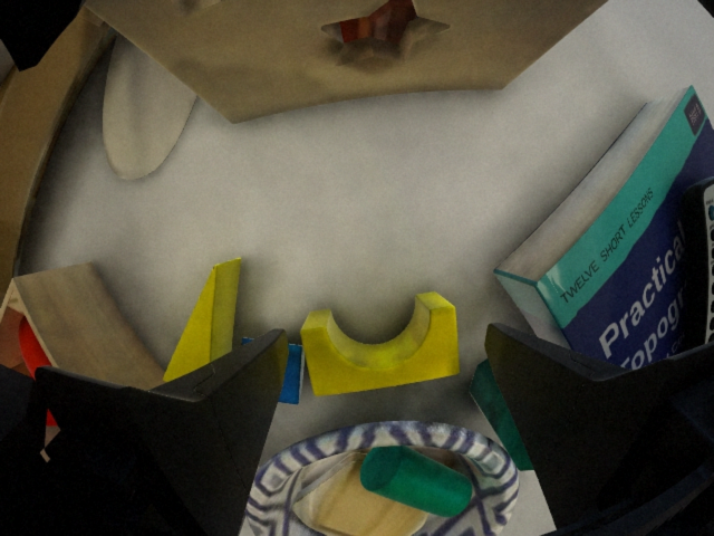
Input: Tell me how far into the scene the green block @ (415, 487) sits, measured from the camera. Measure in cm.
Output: 12 cm
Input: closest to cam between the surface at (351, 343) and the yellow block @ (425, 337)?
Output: the yellow block @ (425, 337)
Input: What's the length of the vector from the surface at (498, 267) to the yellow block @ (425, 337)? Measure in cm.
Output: 6 cm
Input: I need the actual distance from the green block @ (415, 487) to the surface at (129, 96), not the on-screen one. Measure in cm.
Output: 25 cm
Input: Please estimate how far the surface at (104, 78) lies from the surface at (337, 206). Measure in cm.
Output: 18 cm
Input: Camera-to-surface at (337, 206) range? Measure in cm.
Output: 14 cm
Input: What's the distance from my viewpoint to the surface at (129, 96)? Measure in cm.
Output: 12 cm
